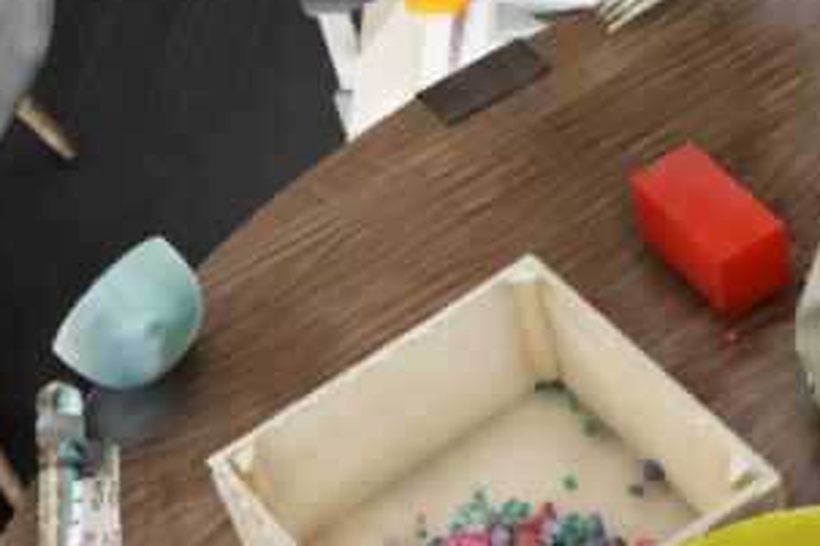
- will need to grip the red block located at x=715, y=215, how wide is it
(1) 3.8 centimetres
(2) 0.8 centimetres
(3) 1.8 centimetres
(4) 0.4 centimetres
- 1
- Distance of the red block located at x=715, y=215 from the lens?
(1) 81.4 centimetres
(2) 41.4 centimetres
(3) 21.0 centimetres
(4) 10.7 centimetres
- 1
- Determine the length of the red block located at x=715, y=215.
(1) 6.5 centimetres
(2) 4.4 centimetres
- 1
